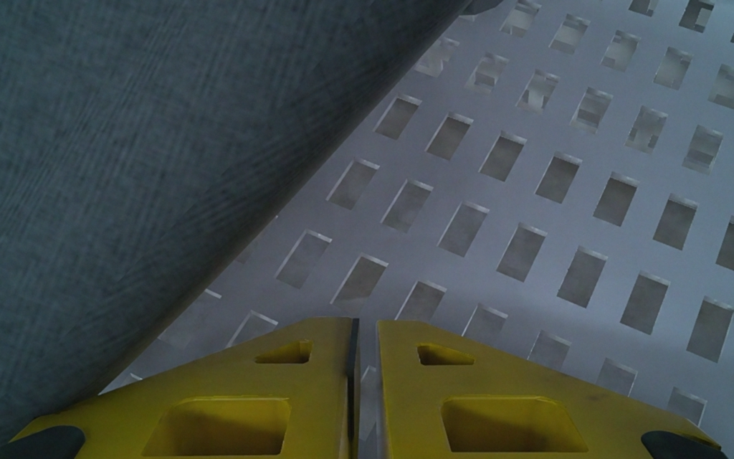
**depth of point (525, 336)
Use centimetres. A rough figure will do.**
12 centimetres

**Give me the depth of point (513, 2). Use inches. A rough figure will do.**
6 inches

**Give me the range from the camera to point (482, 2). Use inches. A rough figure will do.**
5 inches

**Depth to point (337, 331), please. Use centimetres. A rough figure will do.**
9 centimetres

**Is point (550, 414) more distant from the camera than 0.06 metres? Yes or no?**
yes

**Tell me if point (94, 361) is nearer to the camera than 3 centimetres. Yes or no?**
no

